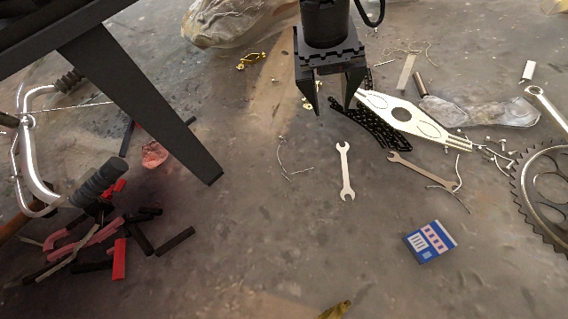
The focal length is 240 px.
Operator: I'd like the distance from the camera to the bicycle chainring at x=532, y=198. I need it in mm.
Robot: around 355 mm
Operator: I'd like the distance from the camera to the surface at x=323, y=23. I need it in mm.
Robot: around 270 mm
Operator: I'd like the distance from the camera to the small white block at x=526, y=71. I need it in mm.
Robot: around 459 mm
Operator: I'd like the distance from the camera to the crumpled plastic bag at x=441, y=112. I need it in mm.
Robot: around 441 mm
